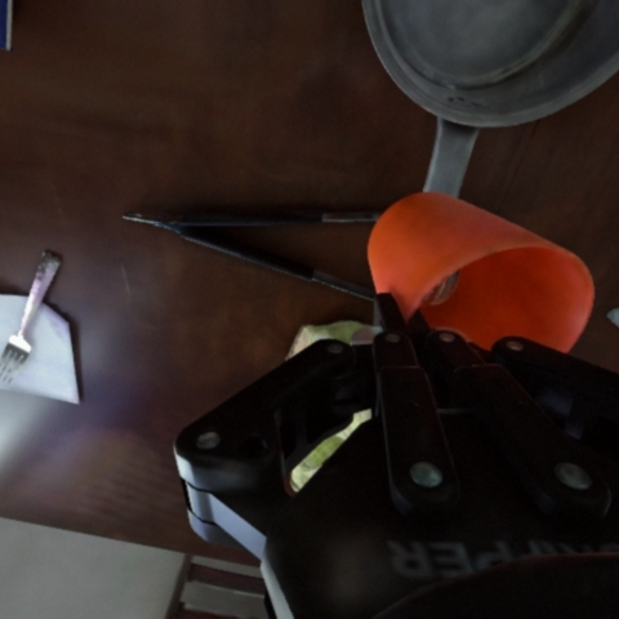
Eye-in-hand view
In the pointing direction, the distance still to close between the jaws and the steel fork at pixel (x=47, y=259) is twenty-four centimetres.
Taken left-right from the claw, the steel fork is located thirty centimetres left.
